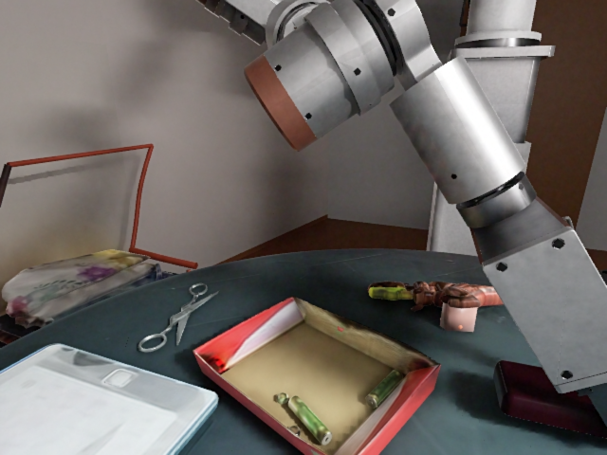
how far away is the spot at pixel [459, 124] from the camera in this shot
Tell me briefly.

About 8.6 in from the camera.

is the chair at [188, 263] nearer to camera compared to the spot at pixel [179, 119]
(yes/no)

yes

What's the distance to the silver scissors at [190, 305] from the camera position? Tell me briefly.

About 17.4 in from the camera.

What's the camera depth reading for the green battery at [389, 381]? Tell me briefly.

12.1 in, roughly.

Estimate the depth separation of the spot at pixel [64, 136] relative to the flowered cloth at [25, 296]. Tell me briefly.

The spot at pixel [64, 136] sits 18.5 in further back.

What's the straight distance from the silver scissors at [190, 305] over to the green battery at [389, 381]? Tell me briefly.

Roughly 9.8 in in a straight line.

Give me the range from the camera to the spot at pixel [42, 217]. Tell me briefly.

54.1 in.

Find the distance between the spot at pixel [48, 43] and the camera. Tell me briefly.

Maybe 50.8 in.

